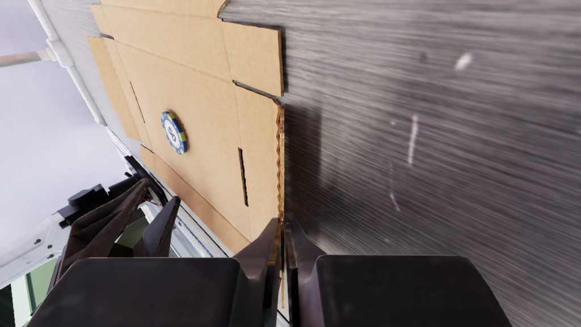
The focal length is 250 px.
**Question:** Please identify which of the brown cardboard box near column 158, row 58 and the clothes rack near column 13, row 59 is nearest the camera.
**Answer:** the brown cardboard box

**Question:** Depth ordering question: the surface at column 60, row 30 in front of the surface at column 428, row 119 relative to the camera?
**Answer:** no

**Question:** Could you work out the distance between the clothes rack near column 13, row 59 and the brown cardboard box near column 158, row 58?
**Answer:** 54.0 cm

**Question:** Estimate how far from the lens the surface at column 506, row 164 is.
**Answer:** 6.2 cm

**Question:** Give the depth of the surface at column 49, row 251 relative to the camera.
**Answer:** 41.2 cm

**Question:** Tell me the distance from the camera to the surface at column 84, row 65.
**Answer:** 45.7 cm

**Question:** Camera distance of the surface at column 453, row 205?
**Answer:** 7.7 cm

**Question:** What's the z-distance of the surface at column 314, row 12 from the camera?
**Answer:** 8.0 cm

